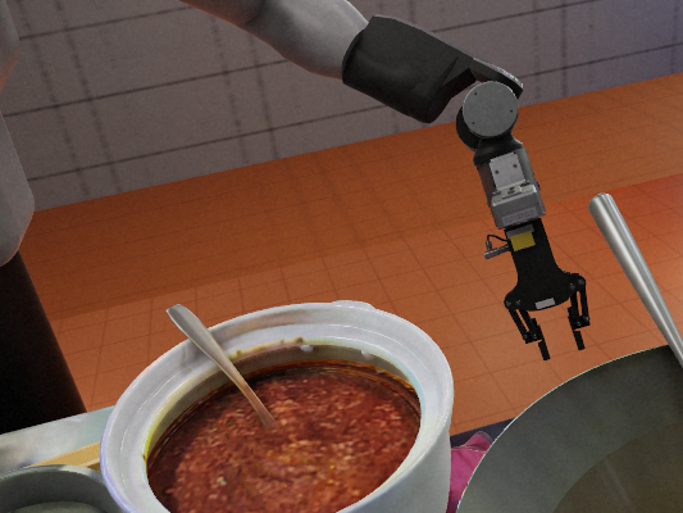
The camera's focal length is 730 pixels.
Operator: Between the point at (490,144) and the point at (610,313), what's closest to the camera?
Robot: The point at (490,144)
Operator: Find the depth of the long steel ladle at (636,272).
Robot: 57.3 cm
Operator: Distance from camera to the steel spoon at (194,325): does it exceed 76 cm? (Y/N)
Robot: N
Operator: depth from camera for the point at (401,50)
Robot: 81.6 cm
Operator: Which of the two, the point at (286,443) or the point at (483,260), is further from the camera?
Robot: The point at (483,260)
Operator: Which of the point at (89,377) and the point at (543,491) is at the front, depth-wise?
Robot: The point at (543,491)
